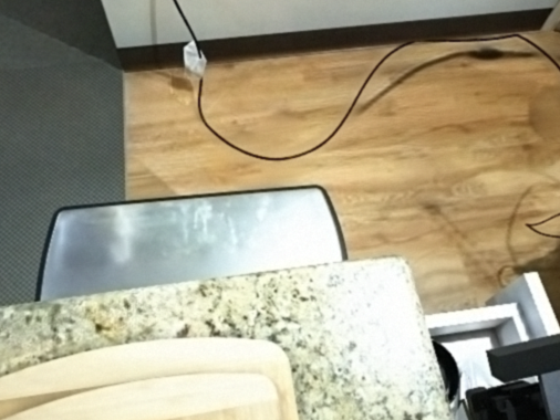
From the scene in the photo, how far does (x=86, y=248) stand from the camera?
31.41 inches

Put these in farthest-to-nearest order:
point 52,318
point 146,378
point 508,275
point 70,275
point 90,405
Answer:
point 508,275, point 70,275, point 52,318, point 146,378, point 90,405

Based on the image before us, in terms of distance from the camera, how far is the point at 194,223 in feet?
2.712

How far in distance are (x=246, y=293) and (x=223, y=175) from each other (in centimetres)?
109.4

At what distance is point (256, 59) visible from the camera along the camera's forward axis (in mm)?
1862

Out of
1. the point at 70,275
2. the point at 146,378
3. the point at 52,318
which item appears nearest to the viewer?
the point at 146,378

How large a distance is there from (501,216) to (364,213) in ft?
1.407

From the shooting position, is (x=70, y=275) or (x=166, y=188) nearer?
(x=70, y=275)

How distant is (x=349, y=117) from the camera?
5.767 feet

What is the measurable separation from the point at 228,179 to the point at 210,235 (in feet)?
2.686

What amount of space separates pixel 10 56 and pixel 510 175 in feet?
5.879

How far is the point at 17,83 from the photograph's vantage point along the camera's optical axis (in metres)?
1.770

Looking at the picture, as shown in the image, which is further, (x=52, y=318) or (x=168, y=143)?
(x=168, y=143)

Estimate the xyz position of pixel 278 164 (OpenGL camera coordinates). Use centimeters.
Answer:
(-0.6, 15.0, -165.8)

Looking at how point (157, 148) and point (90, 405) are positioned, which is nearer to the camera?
point (90, 405)

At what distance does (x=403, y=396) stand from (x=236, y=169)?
1.197 meters

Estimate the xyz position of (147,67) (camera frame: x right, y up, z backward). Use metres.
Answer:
(-0.476, 0.511, -1.822)

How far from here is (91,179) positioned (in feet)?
5.253

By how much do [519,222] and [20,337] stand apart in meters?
1.479

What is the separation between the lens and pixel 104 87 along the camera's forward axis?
177.6cm

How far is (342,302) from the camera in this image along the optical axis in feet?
1.855

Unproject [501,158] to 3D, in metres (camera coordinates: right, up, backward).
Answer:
(0.733, 0.169, -1.704)

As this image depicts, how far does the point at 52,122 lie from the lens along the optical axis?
5.574 ft
